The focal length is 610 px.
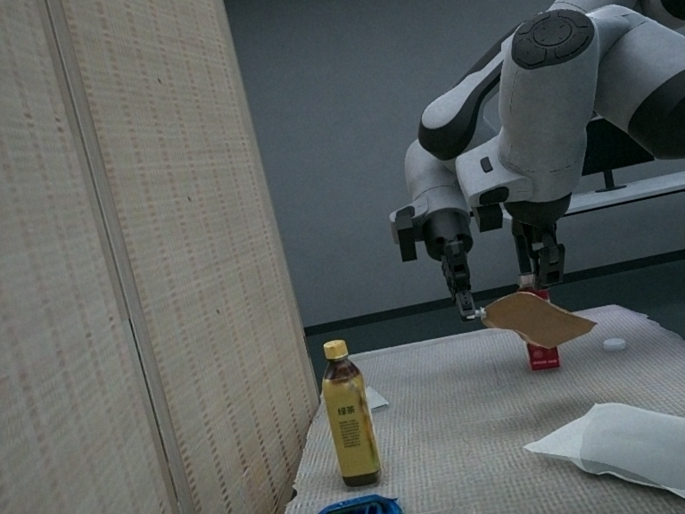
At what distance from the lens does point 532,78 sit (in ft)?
1.750

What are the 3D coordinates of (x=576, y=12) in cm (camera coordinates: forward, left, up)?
(54.0, -20.8, 21.7)

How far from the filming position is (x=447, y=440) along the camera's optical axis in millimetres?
951

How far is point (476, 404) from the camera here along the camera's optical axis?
1.062 metres

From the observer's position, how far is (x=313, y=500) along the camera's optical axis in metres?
0.859

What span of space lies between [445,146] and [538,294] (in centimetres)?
37.6

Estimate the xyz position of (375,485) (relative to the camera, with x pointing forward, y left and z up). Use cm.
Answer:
(86.0, -4.7, -32.4)

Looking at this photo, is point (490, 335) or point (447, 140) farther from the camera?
point (490, 335)

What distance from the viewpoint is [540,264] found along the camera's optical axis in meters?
0.698

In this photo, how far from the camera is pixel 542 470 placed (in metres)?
0.804

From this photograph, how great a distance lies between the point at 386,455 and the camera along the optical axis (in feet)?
3.102

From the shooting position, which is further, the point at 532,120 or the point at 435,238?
the point at 435,238

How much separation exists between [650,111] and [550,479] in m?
0.479

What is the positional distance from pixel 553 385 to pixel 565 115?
0.650 m

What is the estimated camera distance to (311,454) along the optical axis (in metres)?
1.008

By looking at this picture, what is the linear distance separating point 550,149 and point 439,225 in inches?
14.45

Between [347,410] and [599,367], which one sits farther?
[599,367]
